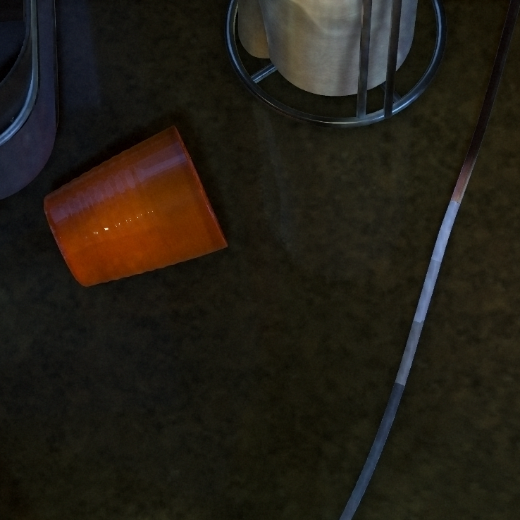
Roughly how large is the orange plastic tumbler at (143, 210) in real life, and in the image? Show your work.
Real size ≈ 8.9 cm
Opposite edges: (58, 247), (202, 185)
Size in pixels = √((202 − 58)² + (247 − 185)²) = 157 px
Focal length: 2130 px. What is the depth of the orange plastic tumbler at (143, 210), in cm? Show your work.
Distance = focal length × real size / size in pixels = 2130 × 8.9 / 157 = 120.7 cm
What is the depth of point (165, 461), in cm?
120.9
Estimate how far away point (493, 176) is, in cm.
126.3
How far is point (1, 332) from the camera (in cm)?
123.9
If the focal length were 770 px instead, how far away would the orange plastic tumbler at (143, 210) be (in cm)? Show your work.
Distance = focal length × real size / size in pixels = 770 × 8.9 / 157 = 43.6 cm
